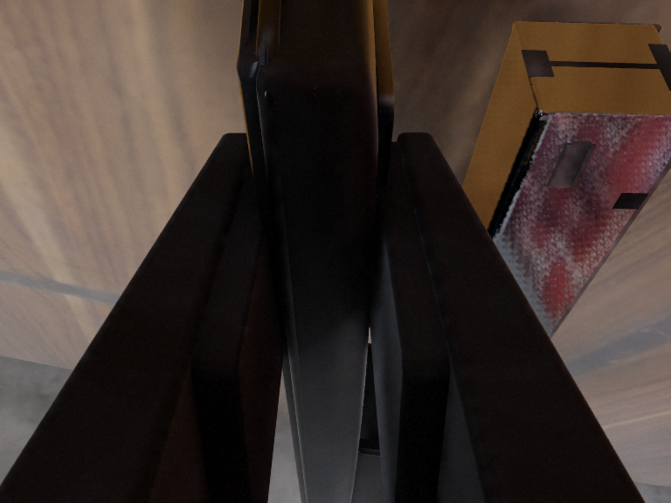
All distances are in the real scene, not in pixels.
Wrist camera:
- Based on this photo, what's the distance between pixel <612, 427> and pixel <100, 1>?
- ~16.1 inches
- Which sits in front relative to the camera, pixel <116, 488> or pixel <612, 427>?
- Pixel <116, 488>
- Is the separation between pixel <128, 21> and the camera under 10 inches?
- Yes
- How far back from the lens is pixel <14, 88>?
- ~7.1 inches
